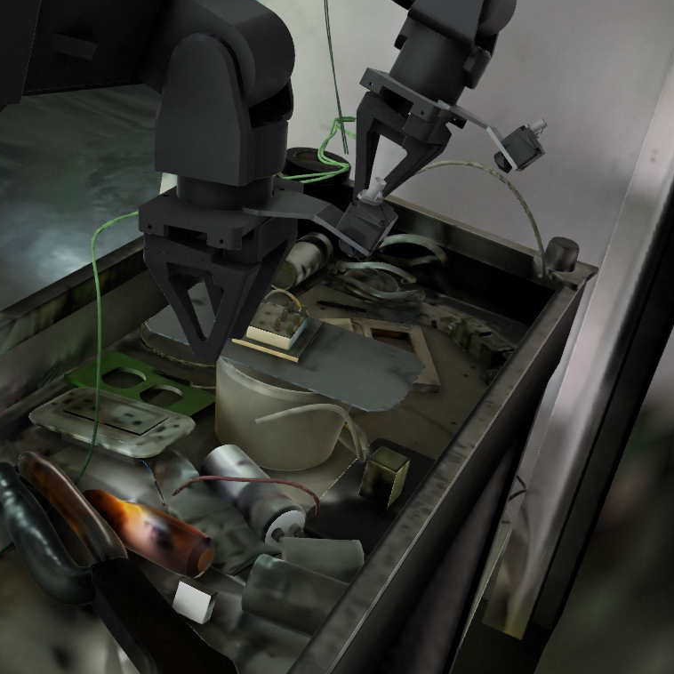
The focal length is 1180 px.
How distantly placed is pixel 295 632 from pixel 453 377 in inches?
15.69

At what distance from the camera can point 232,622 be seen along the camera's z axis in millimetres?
737

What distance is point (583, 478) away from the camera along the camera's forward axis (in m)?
2.08

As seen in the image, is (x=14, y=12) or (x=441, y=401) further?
(x=441, y=401)

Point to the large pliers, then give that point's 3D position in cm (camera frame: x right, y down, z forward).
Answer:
(162,656), at (-9.8, 17.9, 66.3)

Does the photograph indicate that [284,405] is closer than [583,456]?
Yes

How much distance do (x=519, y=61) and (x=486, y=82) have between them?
2.55 inches

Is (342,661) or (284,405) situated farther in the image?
(284,405)

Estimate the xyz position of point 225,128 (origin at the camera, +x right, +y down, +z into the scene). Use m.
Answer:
(-0.061, -0.114, 0.649)

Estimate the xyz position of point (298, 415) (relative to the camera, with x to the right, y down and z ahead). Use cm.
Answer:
(-2.8, 5.7, 86.1)

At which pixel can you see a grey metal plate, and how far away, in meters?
(349, 367), 0.888 meters

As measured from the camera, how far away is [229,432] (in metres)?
0.89

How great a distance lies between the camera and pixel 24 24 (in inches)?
21.34

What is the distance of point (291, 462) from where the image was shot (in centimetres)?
88.8

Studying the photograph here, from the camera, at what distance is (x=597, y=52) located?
1828mm

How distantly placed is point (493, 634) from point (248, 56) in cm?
172.4

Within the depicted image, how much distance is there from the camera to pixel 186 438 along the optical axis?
907 mm

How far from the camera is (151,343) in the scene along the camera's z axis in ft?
3.40

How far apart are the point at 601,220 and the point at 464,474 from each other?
1156 mm
